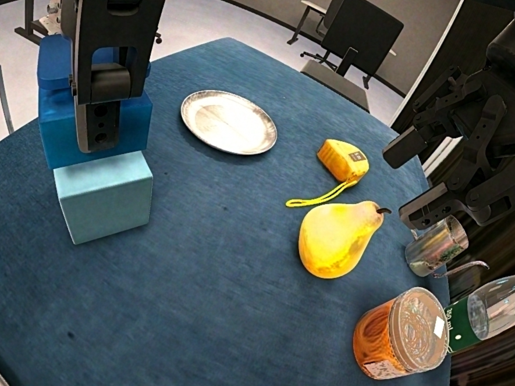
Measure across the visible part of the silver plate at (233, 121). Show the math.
Real span ≈ 13.8 cm
Opposite edges: (182, 102), (275, 142)
Span in the image = √((275 - 182)² + (142 - 102)²) = 101 px
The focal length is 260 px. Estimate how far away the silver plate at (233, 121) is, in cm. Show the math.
Depth = focal length × real span / span in the image = 260 × 13.8 / 101 = 35.5 cm
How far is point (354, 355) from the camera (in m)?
0.181
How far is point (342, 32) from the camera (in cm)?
136.8
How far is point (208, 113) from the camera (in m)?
0.361
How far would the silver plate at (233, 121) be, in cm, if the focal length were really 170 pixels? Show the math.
Depth = focal length × real span / span in the image = 170 × 13.8 / 101 = 23.2 cm
